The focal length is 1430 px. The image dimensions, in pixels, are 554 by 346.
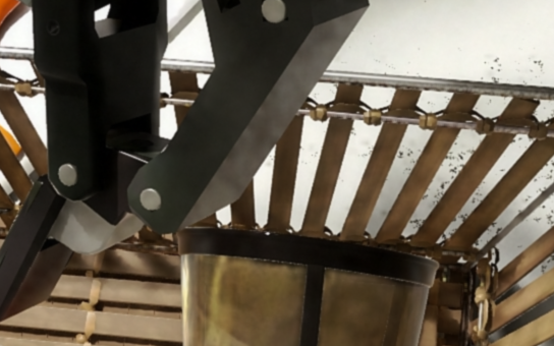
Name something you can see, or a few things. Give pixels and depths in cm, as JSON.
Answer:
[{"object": "small mesh coffee filter", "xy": [338, 328], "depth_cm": 45.1}, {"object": "brown basket", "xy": [95, 344], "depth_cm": 54.1}]

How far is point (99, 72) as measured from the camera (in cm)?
28.1

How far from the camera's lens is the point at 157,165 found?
0.907 feet

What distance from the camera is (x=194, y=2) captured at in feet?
1.88

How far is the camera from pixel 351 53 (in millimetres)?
564

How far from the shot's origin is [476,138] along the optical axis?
0.55 meters

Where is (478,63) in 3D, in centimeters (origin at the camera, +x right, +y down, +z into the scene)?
(7.9, -4.3, 55.7)

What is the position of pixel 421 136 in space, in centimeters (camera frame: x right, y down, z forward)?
(5.6, -1.4, 55.2)

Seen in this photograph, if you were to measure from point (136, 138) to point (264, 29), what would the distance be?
0.05m

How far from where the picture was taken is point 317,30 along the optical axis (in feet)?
0.85

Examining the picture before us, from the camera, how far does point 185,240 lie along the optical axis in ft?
1.56

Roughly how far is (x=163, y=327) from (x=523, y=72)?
17.0 cm

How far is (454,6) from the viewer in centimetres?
56.4

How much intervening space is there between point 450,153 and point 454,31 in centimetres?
5.0

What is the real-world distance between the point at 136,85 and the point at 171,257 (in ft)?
0.83
